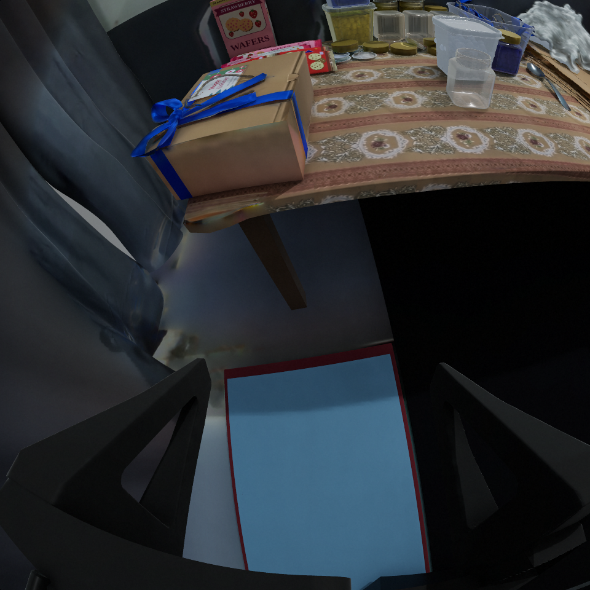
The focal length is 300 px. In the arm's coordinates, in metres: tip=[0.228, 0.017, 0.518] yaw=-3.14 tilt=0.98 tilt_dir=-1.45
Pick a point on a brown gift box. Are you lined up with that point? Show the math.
Brown gift box: pixel (272, 103)
Where the gripper would land if lowered vertically: (361, 420)
Gap right in the image ≈ -0.066 m
Gap up in the image ≈ 0.280 m
Image right, in the arm's axes = (cos(yaw), sin(yaw)) = (cos(-3.14), sin(-3.14)) = (-1.000, -0.002)
Image up, in the arm's axes = (-sin(yaw), cos(yaw)) = (0.002, -1.000)
Move = gap right × image right + gap up × image up = -0.066 × (-1.000, -0.002) + 0.280 × (0.002, -1.000) = (0.067, -0.280) m
Goal = tip + move = (0.228, 0.017) + (0.067, -0.280) = (0.295, -0.263) m
Length of the move = √(0.067² + (-0.280)²) = 0.288 m
Lined up (within 0.02 m)? 0.288 ≥ 0.02, so no
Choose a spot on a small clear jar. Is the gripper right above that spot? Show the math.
Small clear jar: pixel (463, 88)
Where the gripper would land if lowered vertically: (361, 420)
Gap right in the image ≈ 0.181 m
Gap up in the image ≈ 0.391 m
Image right, in the arm's axes = (cos(yaw), sin(yaw)) = (cos(-3.14), sin(-3.14)) = (-1.000, -0.002)
Image up, in the arm's axes = (-sin(yaw), cos(yaw)) = (0.002, -1.000)
Move = gap right × image right + gap up × image up = 0.181 × (-1.000, -0.002) + 0.391 × (0.002, -1.000) = (-0.180, -0.391) m
Goal = tip + move = (0.228, 0.017) + (-0.180, -0.391) = (0.048, -0.374) m
Length of the move = √((-0.180)² + (-0.391)²) = 0.430 m
Lined up (within 0.02 m)? 0.430 ≥ 0.02, so no
